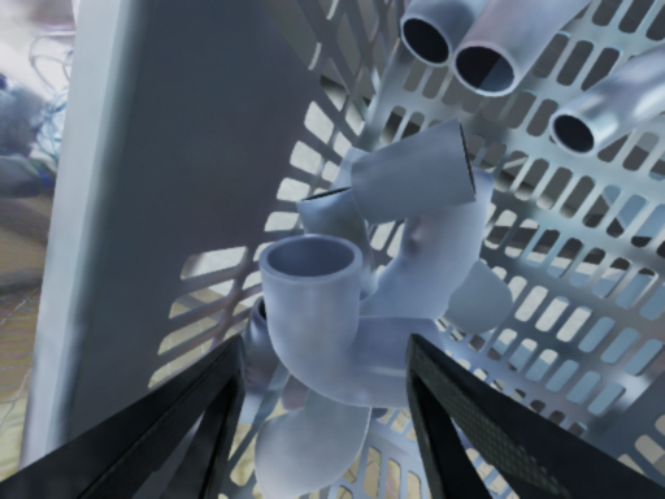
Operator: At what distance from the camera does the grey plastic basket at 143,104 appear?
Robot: Somewhere near 0.058 m.
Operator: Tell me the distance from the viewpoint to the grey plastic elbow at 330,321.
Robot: Roughly 0.104 m.
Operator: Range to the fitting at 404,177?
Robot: It's roughly 0.118 m from the lens.
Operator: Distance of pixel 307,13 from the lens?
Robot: Estimated at 0.089 m.
